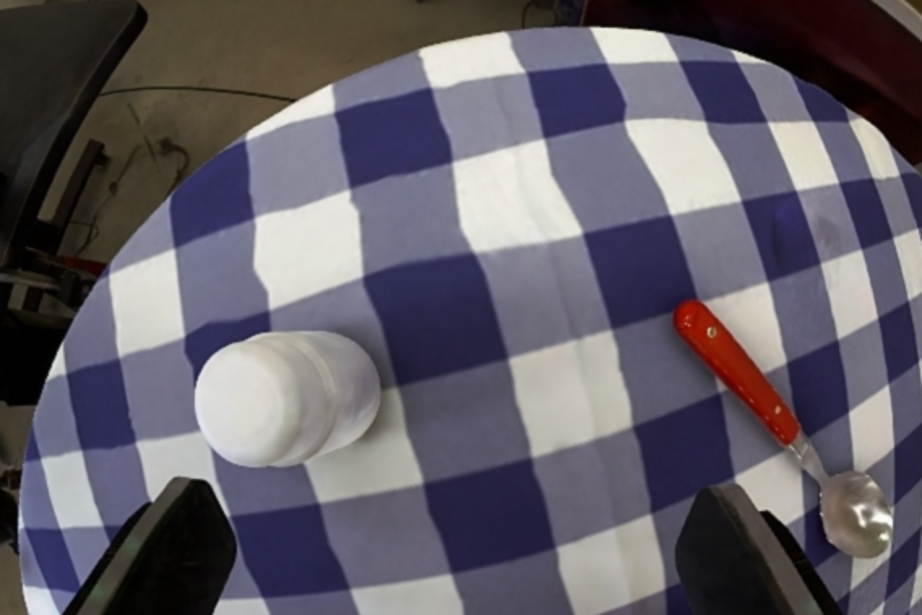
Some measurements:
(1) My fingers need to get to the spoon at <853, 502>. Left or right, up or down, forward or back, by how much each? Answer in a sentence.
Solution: For the tool tip to get to the spoon at <853, 502>, move it 209mm to the right, 93mm down and 48mm forward.
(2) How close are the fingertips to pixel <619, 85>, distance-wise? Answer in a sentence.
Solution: Measured from the fingertips, pixel <619, 85> is 190mm away.
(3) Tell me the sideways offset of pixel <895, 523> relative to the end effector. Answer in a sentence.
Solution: Laterally, pixel <895, 523> lies away from the gripper tips by 274mm to the right.
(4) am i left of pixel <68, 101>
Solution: no
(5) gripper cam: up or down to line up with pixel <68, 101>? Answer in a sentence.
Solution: As shown by the wrist cam, the gripper reaches pixel <68, 101> in aim by moving up.
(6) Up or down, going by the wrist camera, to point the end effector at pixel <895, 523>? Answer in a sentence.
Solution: In the gripper's camera frame, the direction toward pixel <895, 523> is down.
